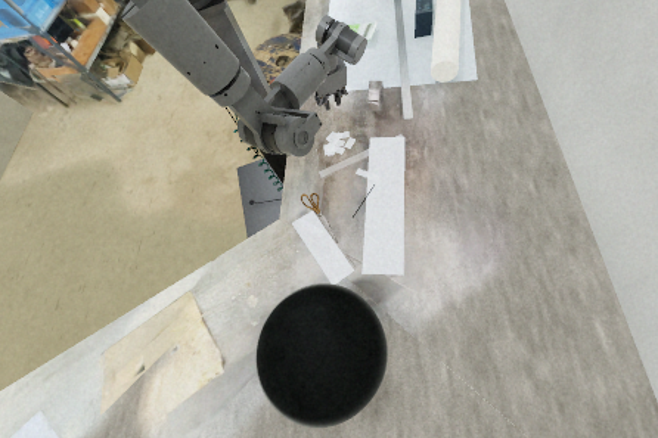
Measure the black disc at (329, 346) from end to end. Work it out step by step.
Actual size ≈ 30.6 cm
Opposite edges: (271, 405), (370, 306)
Size in pixels = √((370 − 271)² + (405 − 306)²) = 140 px
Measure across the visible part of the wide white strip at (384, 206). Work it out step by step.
Actual size ≈ 11.6 cm
Opposite edges: (365, 206), (403, 206)
Size in pixels = 403 − 365 = 38 px
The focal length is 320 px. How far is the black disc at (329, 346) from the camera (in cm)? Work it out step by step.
Distance = focal length × actual size / size in pixels = 320 × 30.6 / 140 = 69.9 cm
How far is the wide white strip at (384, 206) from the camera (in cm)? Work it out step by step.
Distance = focal length × actual size / size in pixels = 320 × 11.6 / 38 = 97.7 cm
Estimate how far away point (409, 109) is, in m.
1.103
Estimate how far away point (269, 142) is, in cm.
54.2
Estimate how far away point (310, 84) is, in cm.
63.7
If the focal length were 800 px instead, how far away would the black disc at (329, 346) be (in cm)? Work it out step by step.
Distance = focal length × actual size / size in pixels = 800 × 30.6 / 140 = 174.9 cm
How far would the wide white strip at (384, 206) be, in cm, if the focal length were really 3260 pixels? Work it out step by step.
Distance = focal length × actual size / size in pixels = 3260 × 11.6 / 38 = 995.2 cm
